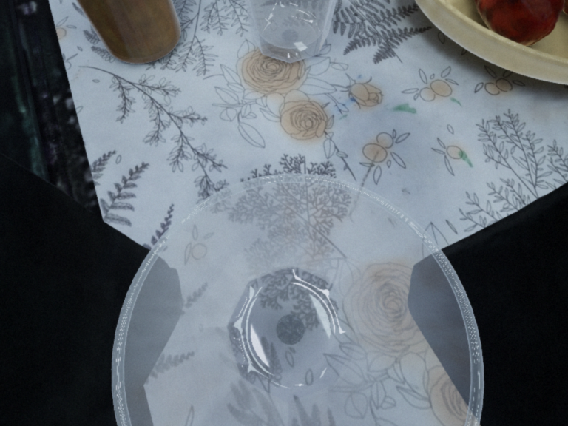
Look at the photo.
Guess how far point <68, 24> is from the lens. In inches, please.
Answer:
Somewhere near 7.9 inches.
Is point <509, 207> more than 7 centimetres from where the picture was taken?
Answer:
Yep.
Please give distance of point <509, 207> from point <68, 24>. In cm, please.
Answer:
Somewhere around 28.1 centimetres.
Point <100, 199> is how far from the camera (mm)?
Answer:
Somewhere near 155 millimetres.
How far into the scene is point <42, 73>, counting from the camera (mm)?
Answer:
Its depth is about 199 millimetres.
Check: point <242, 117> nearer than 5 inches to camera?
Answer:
Nope.
